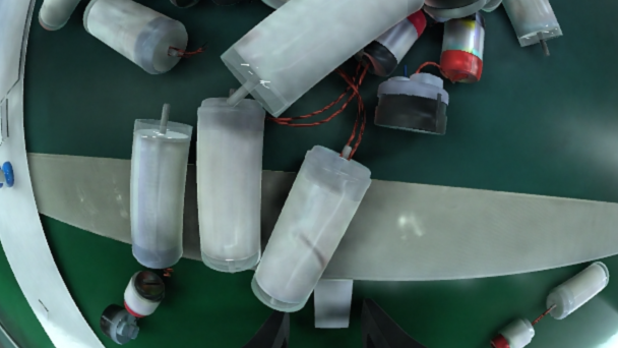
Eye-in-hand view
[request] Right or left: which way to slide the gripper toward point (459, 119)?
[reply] I'd say right.
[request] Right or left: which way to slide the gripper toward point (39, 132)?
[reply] I'd say left.
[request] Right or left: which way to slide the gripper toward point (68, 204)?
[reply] I'd say left.
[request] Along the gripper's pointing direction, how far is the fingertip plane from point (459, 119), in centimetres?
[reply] Point (459, 119): 0.8 cm.
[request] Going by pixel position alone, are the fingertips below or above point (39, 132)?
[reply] In the image, the fingertips are below point (39, 132).
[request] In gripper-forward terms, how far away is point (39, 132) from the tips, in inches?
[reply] Point (39, 132): 0.6 in.
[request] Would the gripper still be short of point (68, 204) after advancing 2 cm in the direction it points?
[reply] no
